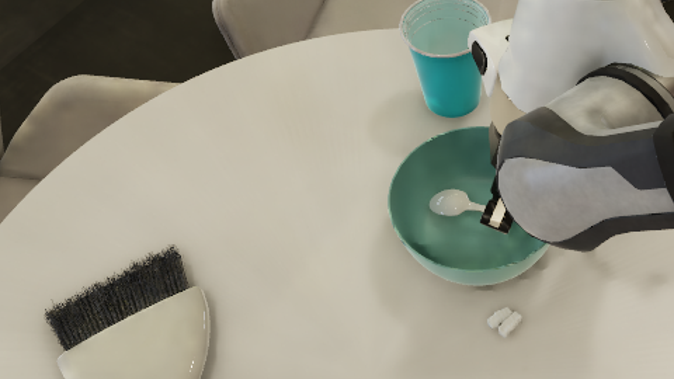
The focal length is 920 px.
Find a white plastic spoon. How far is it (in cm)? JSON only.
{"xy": [448, 205], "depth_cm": 92.1}
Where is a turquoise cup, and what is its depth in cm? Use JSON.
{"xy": [430, 18], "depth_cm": 100.1}
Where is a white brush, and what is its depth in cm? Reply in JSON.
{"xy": [139, 361], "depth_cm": 84.2}
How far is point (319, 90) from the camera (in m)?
1.07
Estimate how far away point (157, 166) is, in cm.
102.4
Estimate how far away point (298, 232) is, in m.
0.95
